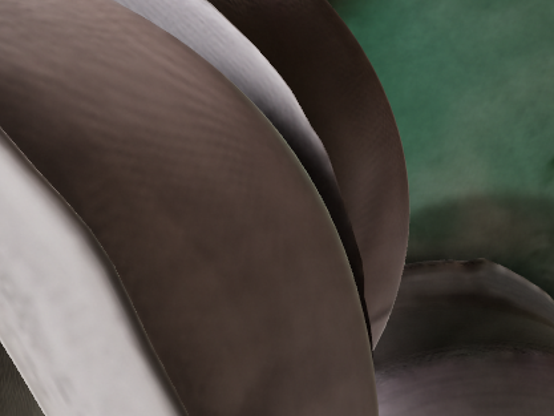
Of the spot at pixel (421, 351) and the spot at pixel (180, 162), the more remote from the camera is the spot at pixel (421, 351).
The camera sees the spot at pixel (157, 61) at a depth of 0.13 meters.
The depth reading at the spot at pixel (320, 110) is 0.21 meters.
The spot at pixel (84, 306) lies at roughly 0.08 meters from the camera.
